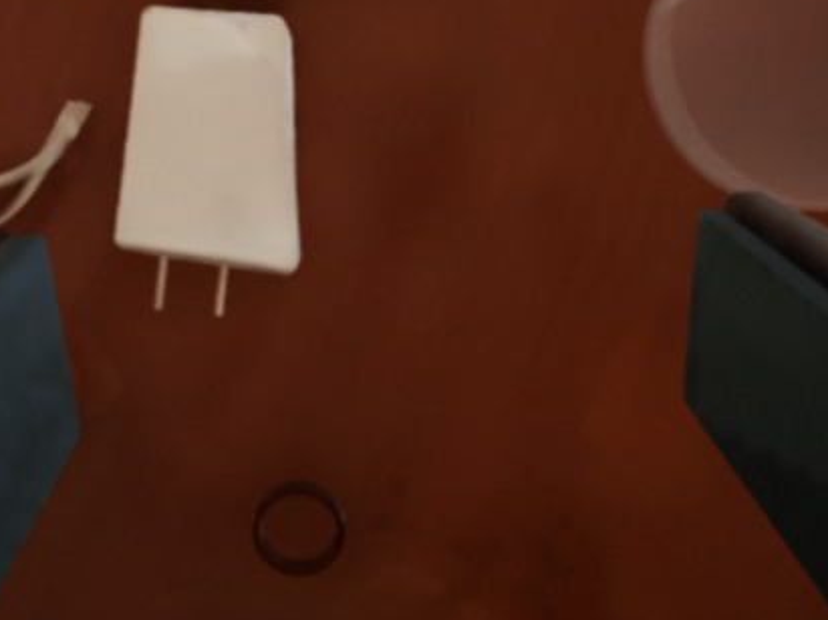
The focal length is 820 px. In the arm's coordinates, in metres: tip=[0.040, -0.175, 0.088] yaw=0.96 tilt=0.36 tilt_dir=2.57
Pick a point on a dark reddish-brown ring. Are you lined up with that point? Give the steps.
Dark reddish-brown ring: pixel (287, 490)
Going straight down, the gripper lands at: (375, 269)
Error right in the image: about -0.023 m
Error up in the image: about -0.049 m
Image right, in the arm's axes = (cos(yaw), sin(yaw)) = (cos(0.96), sin(0.96)) = (0.574, 0.819)
Image up, in the arm's axes = (-sin(yaw), cos(yaw)) = (-0.819, 0.574)
Move = error right * image right + error up * image up = -0.023 * (0.574, 0.819) + (-0.049) * (-0.819, 0.574) = (0.027, -0.047) m
New position = tip + move = (0.040, -0.175) + (0.027, -0.047) = (0.067, -0.222) m
Length of the move = sqrt(0.027^2 + (-0.047)^2) = 0.054 m
Lined up (within 0.02 m)? 0.054 >= 0.02, so no
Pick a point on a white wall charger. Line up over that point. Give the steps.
White wall charger: pixel (230, 75)
Going straight down, the gripper lands at: (375, 269)
Error right in the image: about -0.028 m
Error up in the image: about 0.044 m
Image right, in the arm's axes = (cos(yaw), sin(yaw)) = (cos(0.96), sin(0.96)) = (0.574, 0.819)
Image up, in the arm's axes = (-sin(yaw), cos(yaw)) = (-0.819, 0.574)
Move = error right * image right + error up * image up = -0.028 * (0.574, 0.819) + 0.044 * (-0.819, 0.574) = (-0.052, 0.002) m
New position = tip + move = (0.040, -0.175) + (-0.052, 0.002) = (-0.012, -0.173) m
Length of the move = sqrt((-0.052)^2 + 0.002^2) = 0.052 m
Lined up to begin with (within 0.02 m)? 0.052 >= 0.02, so no
